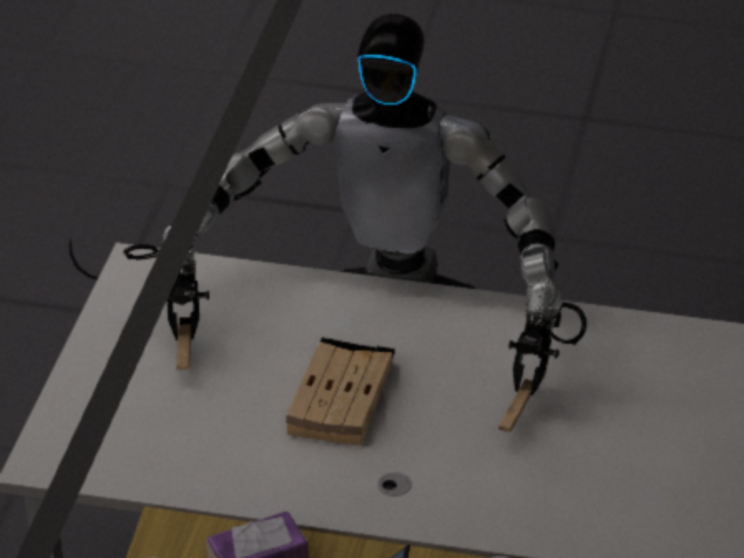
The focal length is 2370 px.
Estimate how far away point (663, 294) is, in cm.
578.3
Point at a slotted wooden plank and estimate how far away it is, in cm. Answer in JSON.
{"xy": [347, 351], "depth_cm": 438.5}
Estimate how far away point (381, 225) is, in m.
4.516
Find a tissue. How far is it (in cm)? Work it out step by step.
Location: (256, 535)
Endpoints: (234, 543), (287, 527)
Apparent size = √((287 - 234)² + (543 - 527)²) = 55 px
Real size ≈ 9.4 cm
Depth = focal length · real size / apparent size = 2370 · 9.4 / 55 = 405.1 cm
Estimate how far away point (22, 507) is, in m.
5.172
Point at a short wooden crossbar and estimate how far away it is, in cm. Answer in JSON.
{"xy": [518, 404], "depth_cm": 427.6}
